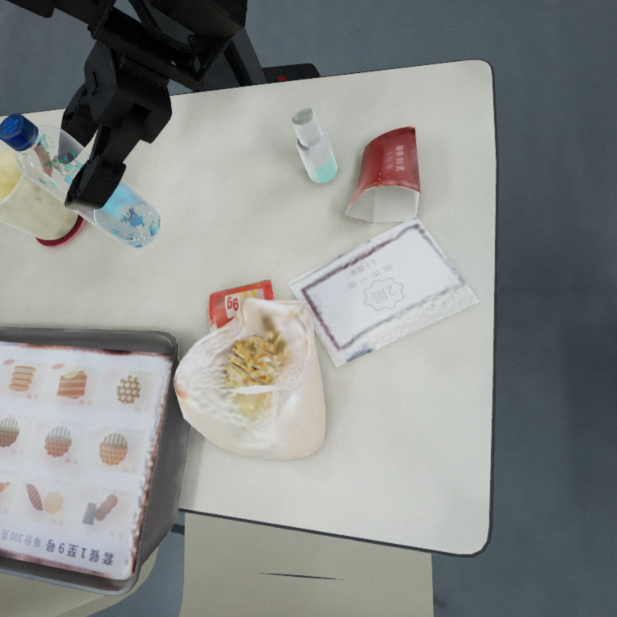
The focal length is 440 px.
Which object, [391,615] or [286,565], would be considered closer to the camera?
[391,615]

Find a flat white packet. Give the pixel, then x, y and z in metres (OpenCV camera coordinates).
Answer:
(361, 299), at (0.062, -0.011, 0.520)

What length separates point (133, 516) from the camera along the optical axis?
0.508 metres

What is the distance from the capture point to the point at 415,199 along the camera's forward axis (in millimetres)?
530

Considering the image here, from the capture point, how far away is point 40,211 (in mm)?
602

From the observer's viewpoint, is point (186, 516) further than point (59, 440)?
Yes

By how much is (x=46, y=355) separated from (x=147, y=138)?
355mm

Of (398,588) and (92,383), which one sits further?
(398,588)

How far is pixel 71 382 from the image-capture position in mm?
583

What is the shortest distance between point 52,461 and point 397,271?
0.487 metres

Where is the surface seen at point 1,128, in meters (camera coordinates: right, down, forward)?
(-0.288, -0.169, 0.415)

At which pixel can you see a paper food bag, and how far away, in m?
(293, 385), 0.458 m

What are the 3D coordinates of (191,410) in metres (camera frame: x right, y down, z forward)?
(-0.127, 0.111, 0.479)

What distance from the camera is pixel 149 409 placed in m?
0.543

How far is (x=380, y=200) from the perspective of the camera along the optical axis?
55.5cm

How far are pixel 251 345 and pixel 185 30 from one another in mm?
712

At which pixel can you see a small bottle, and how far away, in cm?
(322, 162), 54.3 cm

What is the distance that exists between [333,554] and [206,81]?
3.239 ft

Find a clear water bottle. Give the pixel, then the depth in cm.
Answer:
(59, 154), 43.4 cm

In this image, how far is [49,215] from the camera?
0.617 m

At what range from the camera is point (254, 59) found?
99.8cm
